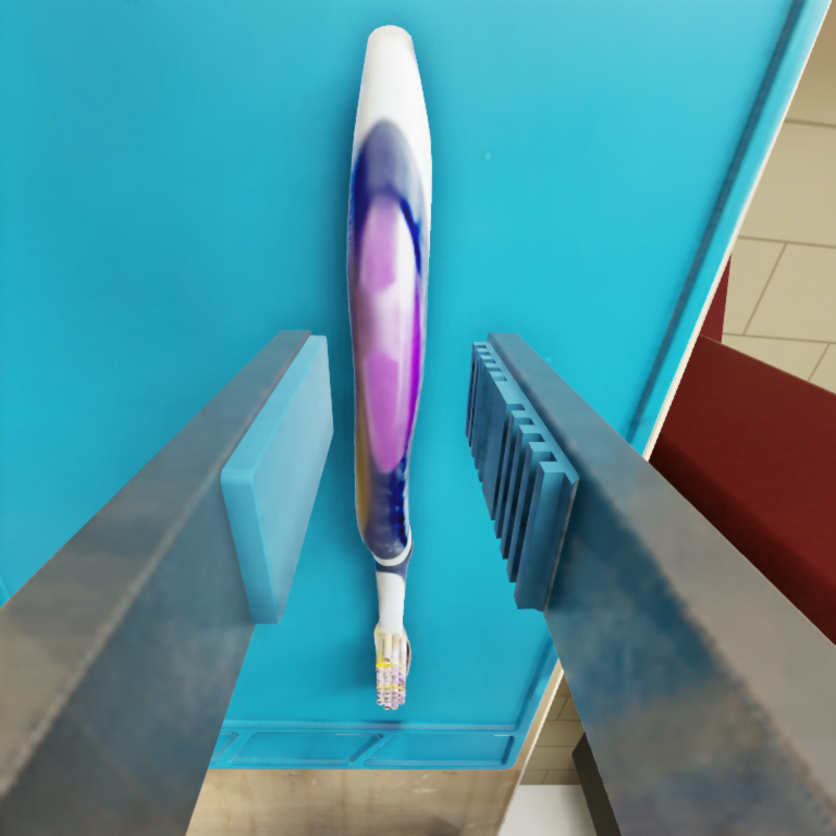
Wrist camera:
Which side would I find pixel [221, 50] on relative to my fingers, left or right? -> left
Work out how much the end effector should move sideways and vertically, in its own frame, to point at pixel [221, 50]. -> left 1.3 inches, up 2.3 inches
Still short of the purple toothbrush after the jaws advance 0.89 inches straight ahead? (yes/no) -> no
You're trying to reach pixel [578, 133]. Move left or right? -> right
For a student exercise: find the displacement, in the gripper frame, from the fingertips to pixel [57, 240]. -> left 2.9 inches, up 1.0 inches, forward 0.9 inches
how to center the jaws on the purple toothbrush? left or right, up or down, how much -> left 0.1 inches, up 0.6 inches
